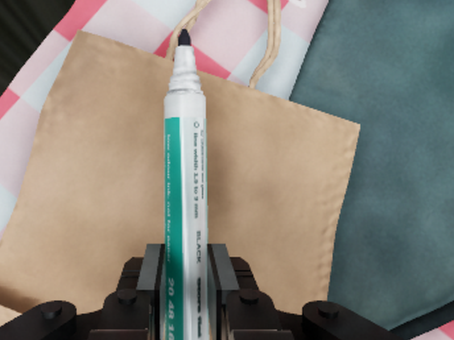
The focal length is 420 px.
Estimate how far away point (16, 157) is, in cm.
21.9
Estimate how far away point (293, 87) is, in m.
0.220
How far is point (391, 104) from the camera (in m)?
0.212
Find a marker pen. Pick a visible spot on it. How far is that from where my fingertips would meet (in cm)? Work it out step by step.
Where the fingertips would meet: pixel (186, 278), depth ~ 14.6 cm
Marker pen: pixel (190, 206), depth ~ 14.6 cm
Forward = object depth - fingertip depth = 14.6 - 14.6 = 0.0 cm
Right of the fingertips ~ 0.2 cm
Down from the fingertips ~ -2.5 cm
Total distance = sqrt(forward**2 + right**2 + down**2) = sqrt(0.0**2 + 0.2**2 + (-2.5)**2) = 2.5 cm
